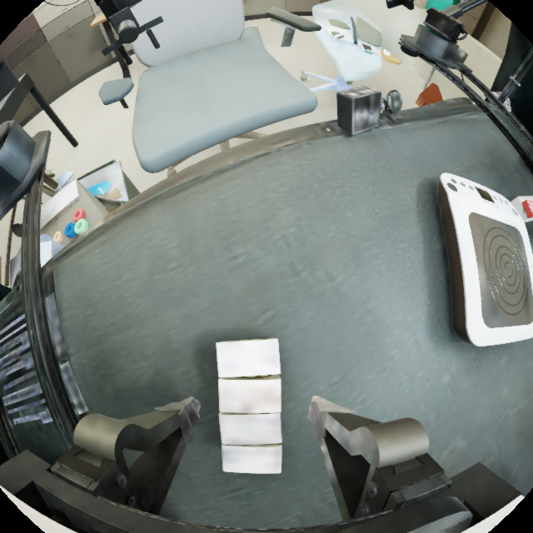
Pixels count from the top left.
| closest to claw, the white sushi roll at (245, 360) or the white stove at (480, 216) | the white sushi roll |
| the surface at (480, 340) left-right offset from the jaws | 19 centimetres right |
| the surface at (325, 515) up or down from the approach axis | down |
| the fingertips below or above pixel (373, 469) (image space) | above |
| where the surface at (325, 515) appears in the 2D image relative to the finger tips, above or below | below |
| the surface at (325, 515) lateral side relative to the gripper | right |
